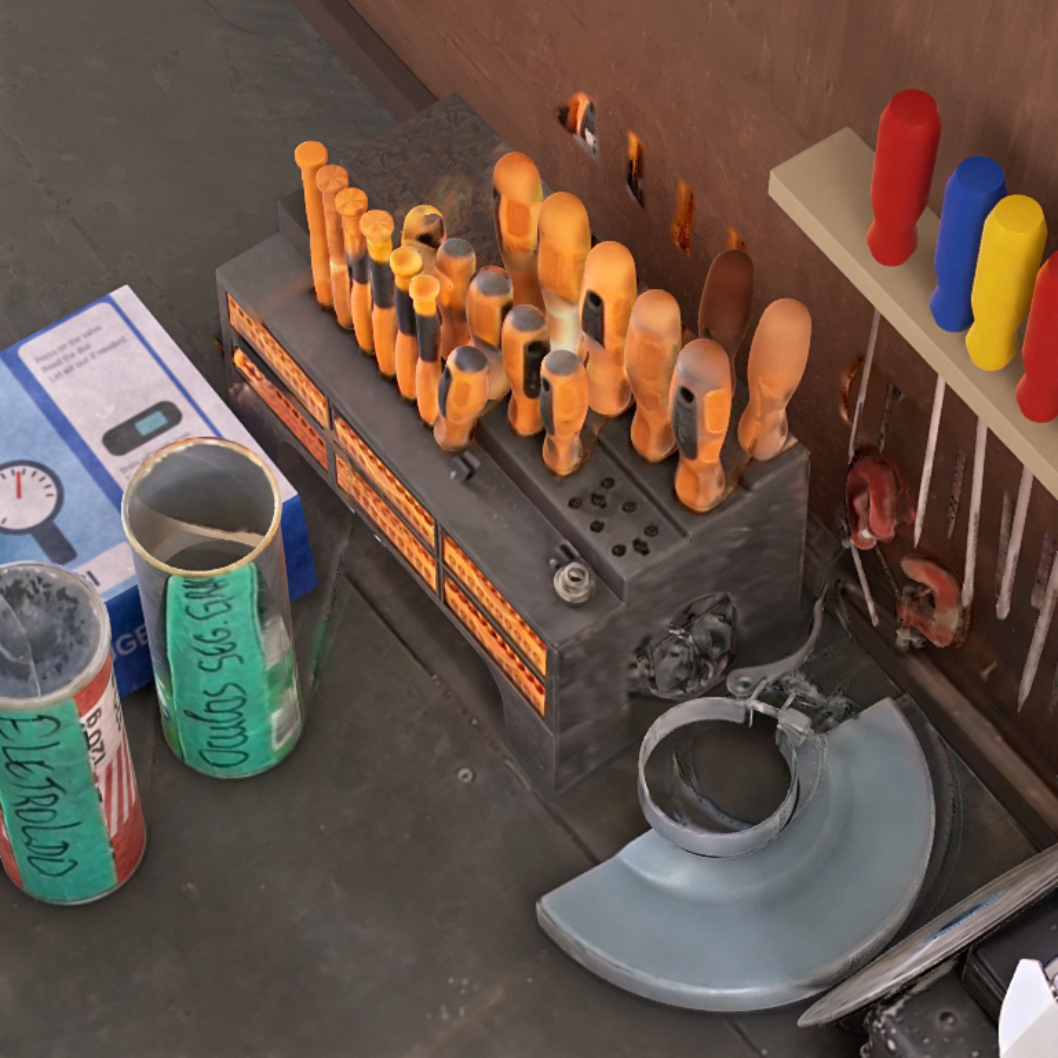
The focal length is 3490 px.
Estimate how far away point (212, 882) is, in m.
1.583
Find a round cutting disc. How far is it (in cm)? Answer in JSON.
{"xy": [933, 934], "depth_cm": 148.8}
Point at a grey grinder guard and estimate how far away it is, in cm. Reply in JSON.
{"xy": [617, 923], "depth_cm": 154.7}
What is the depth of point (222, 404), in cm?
166.6
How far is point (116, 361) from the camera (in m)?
1.678
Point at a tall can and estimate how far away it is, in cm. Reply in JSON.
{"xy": [210, 674], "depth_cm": 153.3}
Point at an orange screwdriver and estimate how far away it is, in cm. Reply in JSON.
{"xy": [568, 404], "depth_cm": 147.1}
